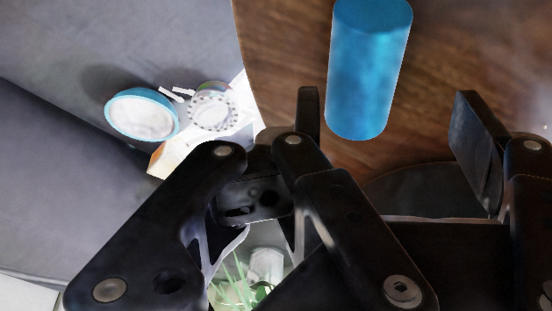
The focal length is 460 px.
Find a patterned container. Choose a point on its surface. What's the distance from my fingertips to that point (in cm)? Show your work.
Where the fingertips would meet: at (383, 110), depth ≈ 17.0 cm
Patterned container: at (217, 96), depth ≈ 114.9 cm
Forward = object depth − fingertip depth = 114.9 − 17.0 = 97.9 cm
Right of the fingertips ≈ -22.7 cm
Down from the fingertips ≈ -9.6 cm
Total distance = √(forward² + right² + down²) = √(97.9² + (-22.7)² + (-9.6)²) = 101.0 cm
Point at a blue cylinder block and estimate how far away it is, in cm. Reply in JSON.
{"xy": [370, 37], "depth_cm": 16.1}
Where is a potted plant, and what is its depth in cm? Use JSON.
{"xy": [269, 261], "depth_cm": 141.9}
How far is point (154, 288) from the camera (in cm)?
8.1
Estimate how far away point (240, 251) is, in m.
1.467
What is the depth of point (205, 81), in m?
1.205
